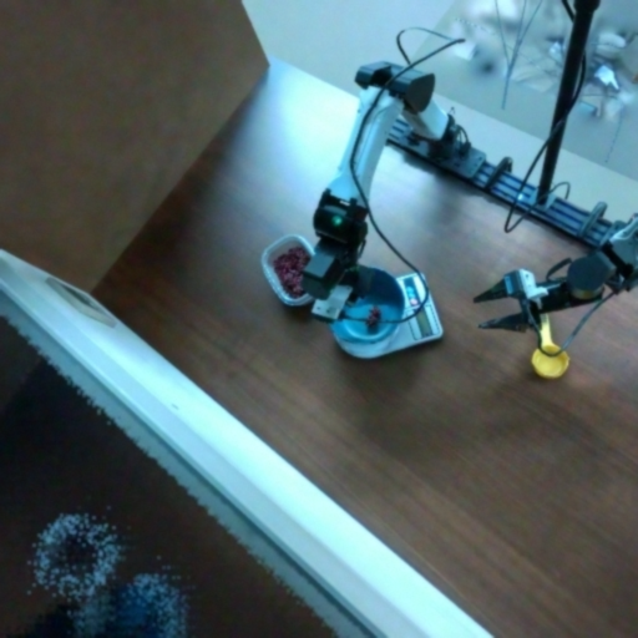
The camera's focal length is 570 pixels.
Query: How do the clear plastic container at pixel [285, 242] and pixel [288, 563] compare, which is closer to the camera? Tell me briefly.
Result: Pretty sure it's pixel [288, 563].
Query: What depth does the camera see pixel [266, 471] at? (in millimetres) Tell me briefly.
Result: Estimated at 985 millimetres.
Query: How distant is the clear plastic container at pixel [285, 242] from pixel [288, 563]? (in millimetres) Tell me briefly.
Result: They're about 738 millimetres apart.
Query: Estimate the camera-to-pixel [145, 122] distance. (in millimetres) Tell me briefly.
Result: Close to 1309 millimetres.
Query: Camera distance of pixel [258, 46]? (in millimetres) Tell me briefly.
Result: Somewhere near 1468 millimetres.
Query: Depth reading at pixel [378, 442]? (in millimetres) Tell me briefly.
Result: Roughly 1182 millimetres from the viewpoint.
